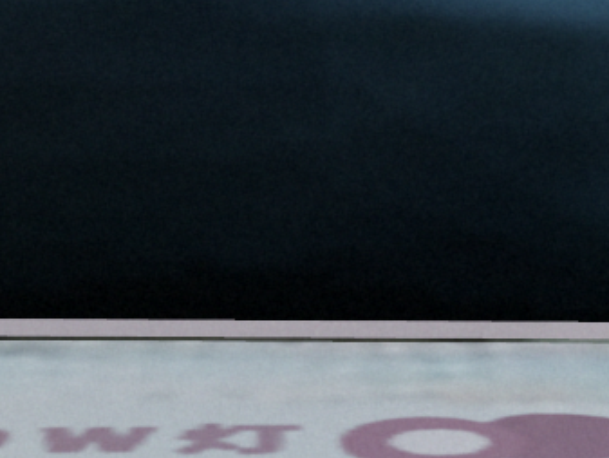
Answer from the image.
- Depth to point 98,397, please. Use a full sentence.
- Point 98,397 has a depth from the camera of 14.7 cm.
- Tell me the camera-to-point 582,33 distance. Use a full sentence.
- Point 582,33 appears at a camera distance of 12.3 cm.
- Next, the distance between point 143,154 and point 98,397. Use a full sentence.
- The vector from point 143,154 to point 98,397 has a length of 2.0 cm.
